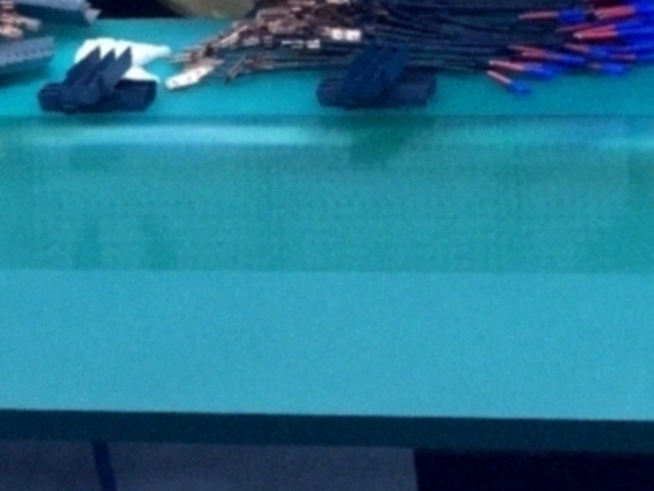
Input: Which sits in front relative to the camera, the spot at x=496, y=379 or the tangled black cables located at x=284, y=28?
Output: The spot at x=496, y=379.
Input: What's the distance from my viewpoint to the spot at x=5, y=142? Roughly is fine.
Output: About 4.5 metres.
Input: Of the spot at x=532, y=394 and the spot at x=30, y=165, which has the smaller depth?
Output: The spot at x=532, y=394.
Input: how far between the tangled black cables located at x=284, y=28 and the spot at x=30, y=165
Roughly is fine.
Output: About 0.4 metres.
Input: Estimate the real-world distance between the spot at x=5, y=142 and the spot at x=537, y=228. Roughly is fine.
Output: About 0.7 metres.
Input: Need depth of the spot at x=537, y=228 from the camera. Roughly is fine.
Output: About 4.1 metres.
Input: Need the closer of the spot at x=445, y=425 and the spot at x=238, y=144 to the camera.
Output: The spot at x=445, y=425.
